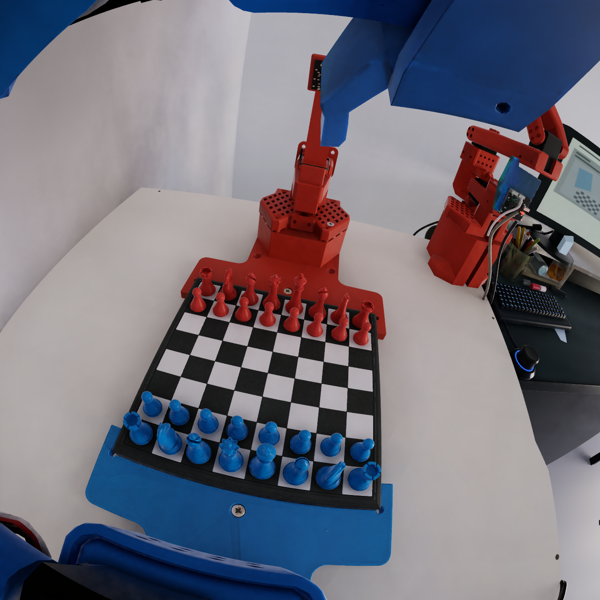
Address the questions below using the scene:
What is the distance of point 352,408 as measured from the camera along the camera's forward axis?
0.226 metres

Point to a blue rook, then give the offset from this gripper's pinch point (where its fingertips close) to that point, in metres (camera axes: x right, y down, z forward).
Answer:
(142,435), offset (-0.094, 0.132, 0.105)

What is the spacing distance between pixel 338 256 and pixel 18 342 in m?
0.382

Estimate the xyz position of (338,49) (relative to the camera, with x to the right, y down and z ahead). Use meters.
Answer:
(0.007, -0.047, 0.045)

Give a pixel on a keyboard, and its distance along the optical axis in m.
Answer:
[539, 312], 0.396 m

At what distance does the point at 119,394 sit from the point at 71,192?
0.885ft

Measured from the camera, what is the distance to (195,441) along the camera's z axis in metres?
0.161

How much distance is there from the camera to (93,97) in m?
0.270

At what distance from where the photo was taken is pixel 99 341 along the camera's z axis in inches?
9.60

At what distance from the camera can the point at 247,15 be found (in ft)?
2.035

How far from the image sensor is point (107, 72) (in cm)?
27.0

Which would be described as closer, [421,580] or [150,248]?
[421,580]

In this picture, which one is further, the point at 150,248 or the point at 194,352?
the point at 150,248

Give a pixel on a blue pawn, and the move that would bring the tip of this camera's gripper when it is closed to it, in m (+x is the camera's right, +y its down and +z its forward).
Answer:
(272, 431), offset (-0.007, 0.125, 0.115)

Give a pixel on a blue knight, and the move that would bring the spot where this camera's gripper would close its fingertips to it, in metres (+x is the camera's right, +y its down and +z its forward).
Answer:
[326,478], offset (0.027, 0.152, 0.100)

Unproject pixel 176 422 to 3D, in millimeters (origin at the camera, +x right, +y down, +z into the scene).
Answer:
(-86, 84, 190)

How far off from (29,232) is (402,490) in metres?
0.440

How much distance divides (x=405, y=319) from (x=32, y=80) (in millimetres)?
486

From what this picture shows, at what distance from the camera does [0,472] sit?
0.131 metres

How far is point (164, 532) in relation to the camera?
0.463 feet

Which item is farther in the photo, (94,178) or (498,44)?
(94,178)
